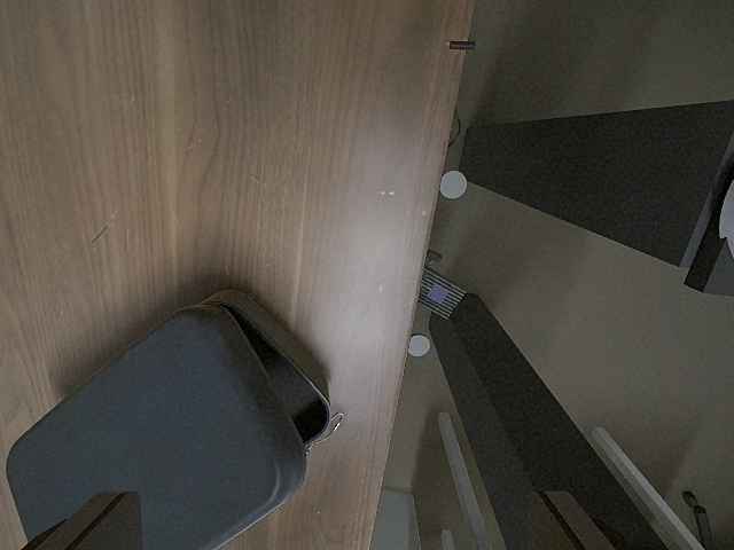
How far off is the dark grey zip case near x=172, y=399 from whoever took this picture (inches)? 11 inches
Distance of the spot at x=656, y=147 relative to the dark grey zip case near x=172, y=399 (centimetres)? 49 centimetres
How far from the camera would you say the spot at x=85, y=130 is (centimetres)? 31 centimetres
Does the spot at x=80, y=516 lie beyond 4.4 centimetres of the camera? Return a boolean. true
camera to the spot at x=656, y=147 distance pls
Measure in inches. 16 inches
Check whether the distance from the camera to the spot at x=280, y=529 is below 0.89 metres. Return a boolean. true
